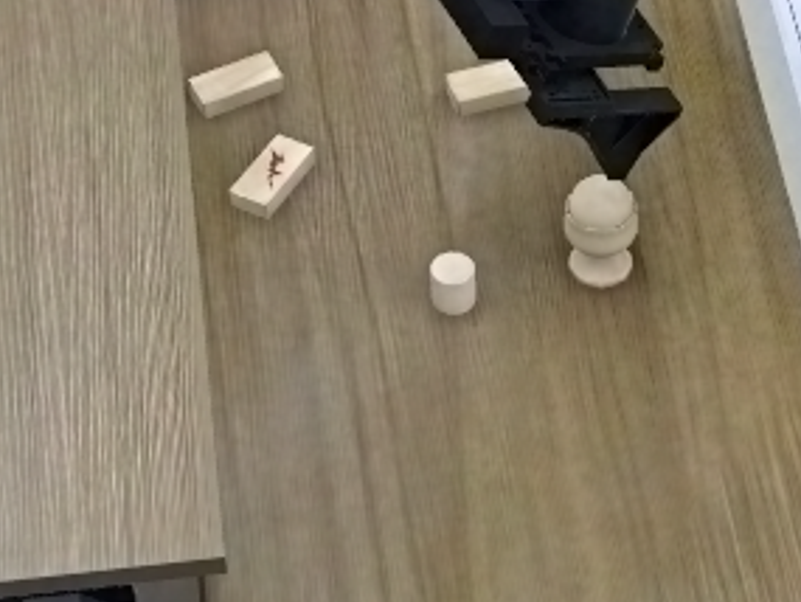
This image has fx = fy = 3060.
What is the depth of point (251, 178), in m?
2.085
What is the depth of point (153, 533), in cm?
172.2
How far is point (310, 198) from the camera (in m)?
2.090
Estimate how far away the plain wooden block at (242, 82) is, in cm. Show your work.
Real size ≈ 6.4 cm
Edges: (194, 100), (278, 69)
Size in pixels = √((278 - 194)² + (100 - 69)²) = 90 px
Depth = focal length · real size / size in pixels = 3060 · 6.4 / 90 = 217.6 cm
